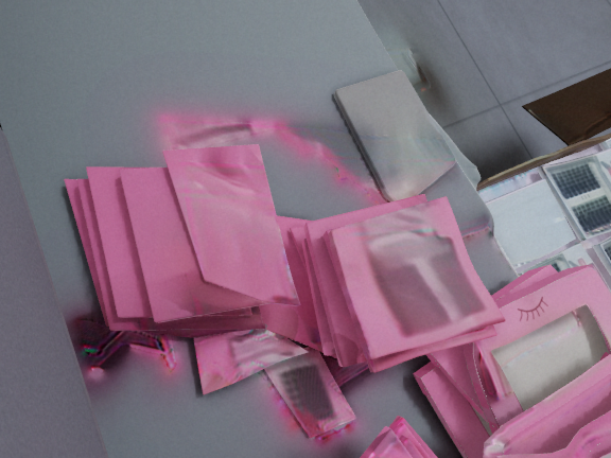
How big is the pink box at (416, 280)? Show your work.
Real span ≈ 16.0 cm
Edges: (394, 211), (436, 343)
Span in the image = √((436 - 394)² + (343 - 211)²) = 139 px
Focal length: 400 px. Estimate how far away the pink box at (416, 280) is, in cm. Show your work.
Depth = focal length × real span / span in the image = 400 × 16.0 / 139 = 46.0 cm
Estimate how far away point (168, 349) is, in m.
0.552
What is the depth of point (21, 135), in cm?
61.6
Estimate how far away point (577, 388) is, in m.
0.479
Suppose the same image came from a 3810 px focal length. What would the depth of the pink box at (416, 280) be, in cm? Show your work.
Depth = focal length × real span / span in the image = 3810 × 16.0 / 139 = 438.6 cm
